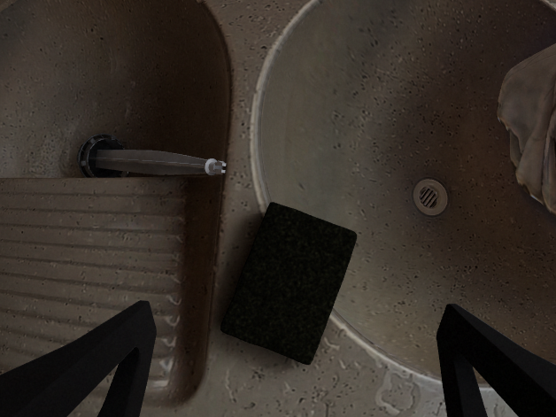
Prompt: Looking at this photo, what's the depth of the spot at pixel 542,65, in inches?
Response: 13.9 inches

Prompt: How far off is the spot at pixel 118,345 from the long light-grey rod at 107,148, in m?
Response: 0.555 meters

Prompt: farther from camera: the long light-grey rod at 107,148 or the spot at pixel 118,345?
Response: the long light-grey rod at 107,148

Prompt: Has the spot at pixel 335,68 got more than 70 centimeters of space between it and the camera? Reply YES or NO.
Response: NO

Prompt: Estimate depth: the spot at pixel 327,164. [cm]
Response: 51.2 centimeters

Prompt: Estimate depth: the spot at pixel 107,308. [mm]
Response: 343 millimeters

